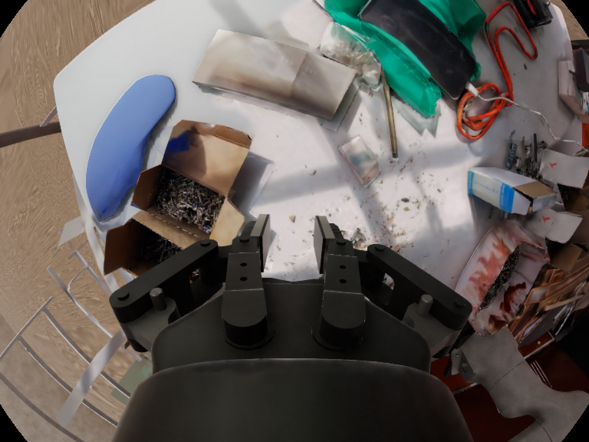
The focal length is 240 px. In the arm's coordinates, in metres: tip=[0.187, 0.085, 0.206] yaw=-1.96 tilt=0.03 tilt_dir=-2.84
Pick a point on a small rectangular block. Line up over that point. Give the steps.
Small rectangular block: pixel (355, 157)
Where the gripper would land: (290, 183)
Gap right in the image ≈ 0.073 m
Gap up in the image ≈ 0.035 m
Image right, in the arm's axes = (cos(yaw), sin(yaw)) = (cos(-1.96), sin(-1.96)) = (-0.379, -0.925)
Image up, in the arm's axes = (-sin(yaw), cos(yaw)) = (0.925, -0.379)
Move = gap right * image right + gap up * image up = 0.073 * (-0.379, -0.925) + 0.035 * (0.925, -0.379) = (0.005, -0.081) m
Target = tip + move = (0.187, 0.085) + (0.005, -0.081) = (0.192, 0.004) m
Distance to move = sqrt(0.005^2 + (-0.081)^2) = 0.081 m
Lined up already (within 0.02 m)? 0.081 >= 0.02, so no
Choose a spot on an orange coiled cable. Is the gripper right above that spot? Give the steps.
Orange coiled cable: pixel (490, 86)
Where the gripper would land: (290, 183)
Gap right in the image ≈ 0.264 m
Gap up in the image ≈ 0.163 m
Image right, in the arm's axes = (cos(yaw), sin(yaw)) = (cos(-1.96), sin(-1.96)) = (-0.379, -0.925)
Image up, in the arm's axes = (-sin(yaw), cos(yaw)) = (0.925, -0.379)
Move = gap right * image right + gap up * image up = 0.264 * (-0.379, -0.925) + 0.163 * (0.925, -0.379) = (0.051, -0.306) m
Target = tip + move = (0.187, 0.085) + (0.051, -0.306) = (0.238, -0.221) m
Distance to move = sqrt(0.051^2 + (-0.306)^2) = 0.310 m
Lined up (within 0.02 m)? 0.310 >= 0.02, so no
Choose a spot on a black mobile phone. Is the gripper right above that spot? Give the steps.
Black mobile phone: pixel (456, 67)
Where the gripper would land: (290, 183)
Gap right in the image ≈ 0.196 m
Gap up in the image ≈ 0.169 m
Image right, in the arm's axes = (cos(yaw), sin(yaw)) = (cos(-1.96), sin(-1.96)) = (-0.379, -0.925)
Image up, in the arm's axes = (-sin(yaw), cos(yaw)) = (0.925, -0.379)
Move = gap right * image right + gap up * image up = 0.196 * (-0.379, -0.925) + 0.169 * (0.925, -0.379) = (0.082, -0.245) m
Target = tip + move = (0.187, 0.085) + (0.082, -0.245) = (0.269, -0.160) m
Distance to move = sqrt(0.082^2 + (-0.245)^2) = 0.258 m
Lined up (within 0.02 m)? 0.258 >= 0.02, so no
